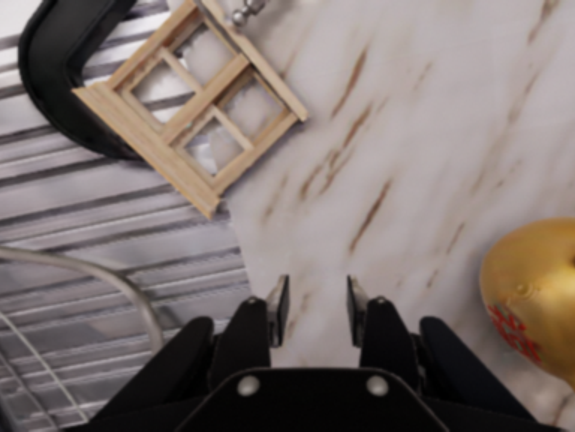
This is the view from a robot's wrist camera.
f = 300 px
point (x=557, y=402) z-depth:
332 mm
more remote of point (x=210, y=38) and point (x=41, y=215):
point (x=41, y=215)
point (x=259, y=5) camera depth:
252 mm
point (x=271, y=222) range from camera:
321 mm
